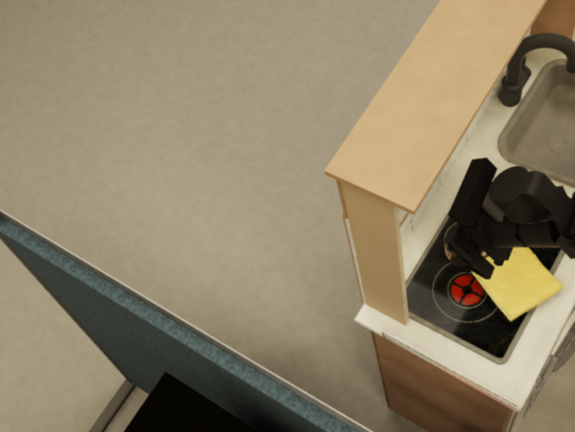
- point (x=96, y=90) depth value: 2.47m
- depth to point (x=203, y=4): 2.57m
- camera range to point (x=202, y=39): 2.49m
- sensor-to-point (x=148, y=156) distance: 2.30m
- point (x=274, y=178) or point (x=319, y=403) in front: point (x=319, y=403)
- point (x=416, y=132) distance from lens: 0.85m
